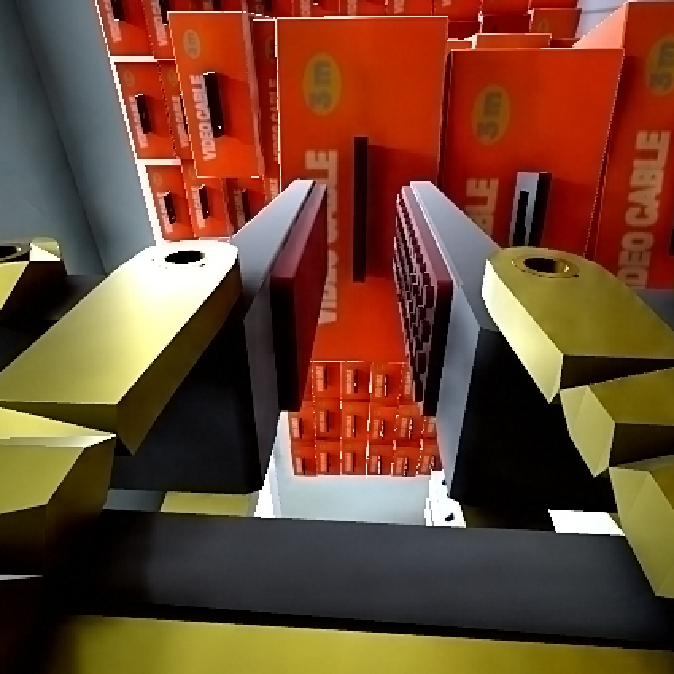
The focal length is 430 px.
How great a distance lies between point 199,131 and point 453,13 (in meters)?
0.308

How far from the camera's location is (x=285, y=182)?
12.4 cm

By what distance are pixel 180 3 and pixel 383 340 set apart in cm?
44.4

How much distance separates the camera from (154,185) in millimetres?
521

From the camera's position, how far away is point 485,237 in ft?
0.208

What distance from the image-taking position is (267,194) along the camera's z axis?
0.529 metres

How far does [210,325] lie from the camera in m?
0.037

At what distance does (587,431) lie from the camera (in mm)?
26

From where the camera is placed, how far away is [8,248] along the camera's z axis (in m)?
0.046

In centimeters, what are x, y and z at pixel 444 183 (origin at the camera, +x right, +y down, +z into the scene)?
(3.2, -4.6, 12.5)

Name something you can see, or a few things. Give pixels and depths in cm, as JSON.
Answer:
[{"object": "video cable box", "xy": [234, 102], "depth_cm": 27.5}]

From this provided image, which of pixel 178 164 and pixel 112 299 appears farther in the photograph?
pixel 178 164

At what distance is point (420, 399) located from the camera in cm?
6.2

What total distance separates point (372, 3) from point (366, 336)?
43.4 centimetres

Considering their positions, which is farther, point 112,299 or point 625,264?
point 625,264

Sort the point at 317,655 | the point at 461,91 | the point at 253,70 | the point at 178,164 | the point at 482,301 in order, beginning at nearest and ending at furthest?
1. the point at 317,655
2. the point at 482,301
3. the point at 461,91
4. the point at 253,70
5. the point at 178,164

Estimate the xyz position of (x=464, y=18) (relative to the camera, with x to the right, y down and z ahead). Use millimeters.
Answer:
(129, -322, 416)

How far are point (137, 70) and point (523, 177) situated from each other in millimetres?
476
